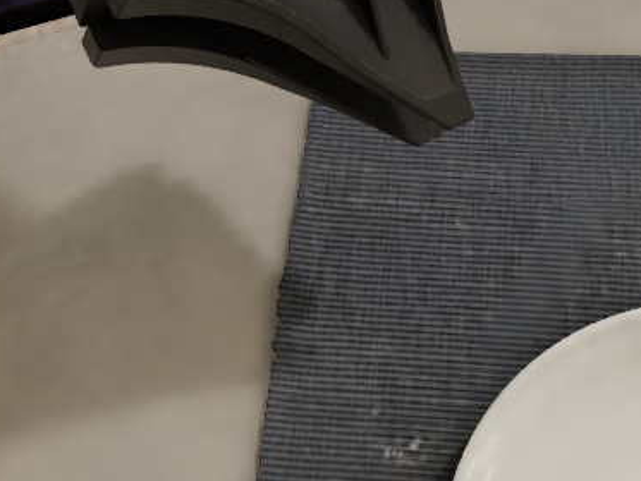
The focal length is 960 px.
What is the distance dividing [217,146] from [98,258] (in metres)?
0.07

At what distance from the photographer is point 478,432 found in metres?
0.34

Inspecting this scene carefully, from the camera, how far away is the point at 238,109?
436mm

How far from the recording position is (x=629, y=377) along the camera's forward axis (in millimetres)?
348

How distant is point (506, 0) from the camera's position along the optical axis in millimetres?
445

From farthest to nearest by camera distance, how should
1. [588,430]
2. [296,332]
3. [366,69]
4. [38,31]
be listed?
[38,31]
[296,332]
[588,430]
[366,69]

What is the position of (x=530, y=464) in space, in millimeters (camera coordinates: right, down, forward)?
(74, 79, 340)

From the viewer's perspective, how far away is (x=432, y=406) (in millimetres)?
364

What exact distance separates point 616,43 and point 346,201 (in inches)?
5.73

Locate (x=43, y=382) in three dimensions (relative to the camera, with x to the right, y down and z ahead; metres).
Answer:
(-0.110, 0.056, 0.389)

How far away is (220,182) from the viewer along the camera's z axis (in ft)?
1.38

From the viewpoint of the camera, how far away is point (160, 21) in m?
0.31

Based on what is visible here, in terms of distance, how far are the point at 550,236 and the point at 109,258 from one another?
0.605ft

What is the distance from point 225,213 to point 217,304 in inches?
1.64

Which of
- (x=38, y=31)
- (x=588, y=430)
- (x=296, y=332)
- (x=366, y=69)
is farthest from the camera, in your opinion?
(x=38, y=31)

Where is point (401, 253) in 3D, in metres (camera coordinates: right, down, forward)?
(0.033, 0.005, 0.393)

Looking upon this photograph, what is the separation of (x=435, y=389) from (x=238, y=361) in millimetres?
79

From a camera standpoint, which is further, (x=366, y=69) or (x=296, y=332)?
(x=296, y=332)

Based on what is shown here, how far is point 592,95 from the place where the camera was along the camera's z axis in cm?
41.5

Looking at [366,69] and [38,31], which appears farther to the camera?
[38,31]

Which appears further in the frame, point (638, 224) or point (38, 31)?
point (38, 31)

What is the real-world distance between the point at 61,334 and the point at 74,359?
0.044 feet

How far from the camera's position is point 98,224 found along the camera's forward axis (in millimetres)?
418
